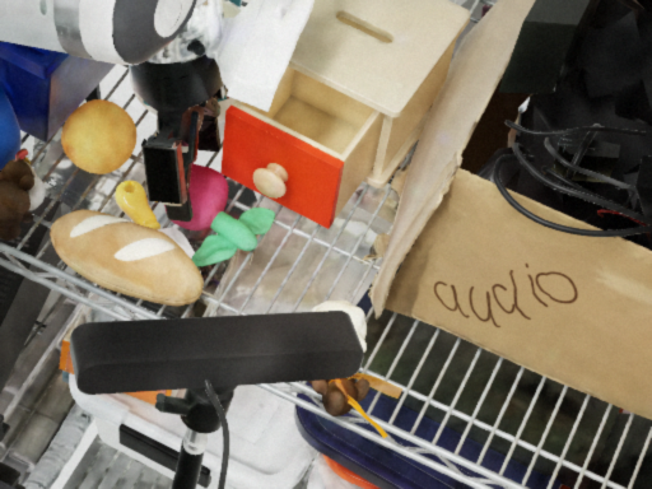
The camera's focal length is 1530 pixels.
[request] depth from camera for the spot at pixel (273, 127)
Report lengths in feet. Digits only.
[reply] 4.4
[request] Taking 2.6 ft as the threshold, is the yellow-orange toy fruit seen at (98, 144) beyond it from the camera?
[reply] Yep
[request] Which is closest to the camera between the spot at pixel (276, 452) and the spot at pixel (339, 192)?
[reply] spot at pixel (339, 192)
[request] Compute the norm of the vector from the brown toy bread loaf seen at (164, 278) to the dark pink toy vegetable seen at (208, 187). Report lengths in feet. Digits only.
[reply] 0.4
[request] camera to the brown toy bread loaf seen at (164, 278) distance pls
Report lengths in feet. Digits only.
[reply] 4.2
[request] The spot at pixel (530, 117) — depth? Report lengths in feet. Digits only.
[reply] 4.1
